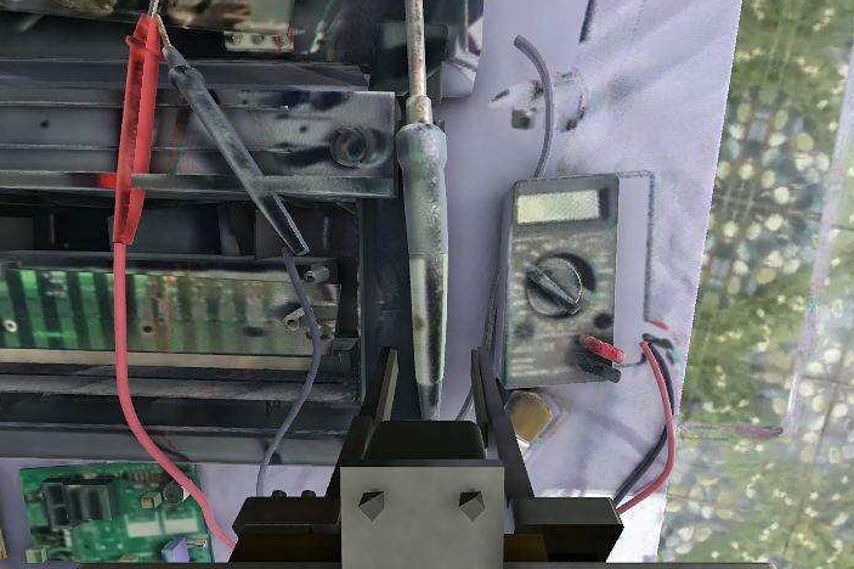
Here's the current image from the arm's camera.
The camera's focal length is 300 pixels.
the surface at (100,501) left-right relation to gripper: Left.
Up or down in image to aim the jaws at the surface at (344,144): Up.
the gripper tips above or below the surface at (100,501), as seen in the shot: Above.
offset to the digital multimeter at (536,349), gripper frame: Right 65 millimetres, then down 23 millimetres, then forward 35 millimetres.
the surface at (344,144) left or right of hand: Left.
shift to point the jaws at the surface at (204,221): Left 151 millimetres, then up 49 millimetres.
